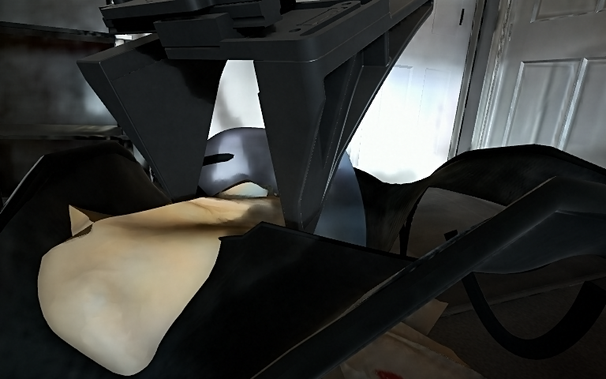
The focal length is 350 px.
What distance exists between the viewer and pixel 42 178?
0.435ft

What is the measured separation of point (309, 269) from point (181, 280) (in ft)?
0.14

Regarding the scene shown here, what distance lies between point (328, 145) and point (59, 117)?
68.89 inches

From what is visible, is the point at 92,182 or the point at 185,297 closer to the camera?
the point at 185,297

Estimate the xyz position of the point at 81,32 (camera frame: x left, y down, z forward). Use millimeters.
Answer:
(756, -535, 1181)

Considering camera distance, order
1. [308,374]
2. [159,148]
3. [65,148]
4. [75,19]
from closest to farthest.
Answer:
[308,374], [159,148], [75,19], [65,148]

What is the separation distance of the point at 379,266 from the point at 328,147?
0.05 m

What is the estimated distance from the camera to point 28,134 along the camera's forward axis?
1.22m

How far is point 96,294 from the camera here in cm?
9.7

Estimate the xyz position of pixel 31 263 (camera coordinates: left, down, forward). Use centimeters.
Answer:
(8.7, 2.4, 11.1)

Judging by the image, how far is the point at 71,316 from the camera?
0.10 m

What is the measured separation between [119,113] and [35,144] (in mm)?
1709

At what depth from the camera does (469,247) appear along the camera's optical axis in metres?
0.07

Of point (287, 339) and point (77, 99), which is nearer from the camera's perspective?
point (287, 339)

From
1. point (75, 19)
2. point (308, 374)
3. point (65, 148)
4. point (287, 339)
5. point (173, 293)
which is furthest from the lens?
point (65, 148)

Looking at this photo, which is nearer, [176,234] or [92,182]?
[176,234]

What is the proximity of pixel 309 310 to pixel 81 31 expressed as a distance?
1445mm

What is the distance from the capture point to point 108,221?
0.12m

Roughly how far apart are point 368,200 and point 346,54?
0.30 meters

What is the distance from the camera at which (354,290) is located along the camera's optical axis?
9.3 cm

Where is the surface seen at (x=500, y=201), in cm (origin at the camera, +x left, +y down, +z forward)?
(-15.6, 1.0, 27.2)

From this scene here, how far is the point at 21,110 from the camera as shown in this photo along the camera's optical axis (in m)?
1.43

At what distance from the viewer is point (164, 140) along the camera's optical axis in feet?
0.55
